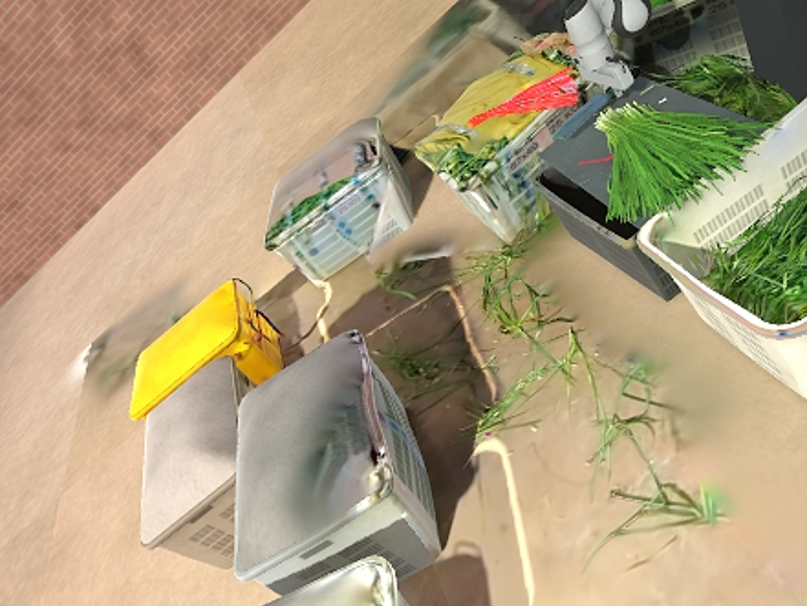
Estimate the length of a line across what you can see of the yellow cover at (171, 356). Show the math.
Actual size ≈ 59.6 cm
Edge pixels: (133, 389), (234, 303)
Size in the image = √((234 − 133)² + (389 − 303)²) = 133 px
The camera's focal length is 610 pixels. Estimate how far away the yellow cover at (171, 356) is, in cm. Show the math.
Depth = focal length × actual size ÷ size in the image = 610 × 59.6 ÷ 133 = 273.4 cm
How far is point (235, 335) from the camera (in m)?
2.43
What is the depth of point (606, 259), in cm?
191.6
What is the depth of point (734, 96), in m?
1.68
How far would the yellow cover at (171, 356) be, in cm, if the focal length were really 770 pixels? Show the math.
Depth = focal length × actual size ÷ size in the image = 770 × 59.6 ÷ 133 = 345.1 cm
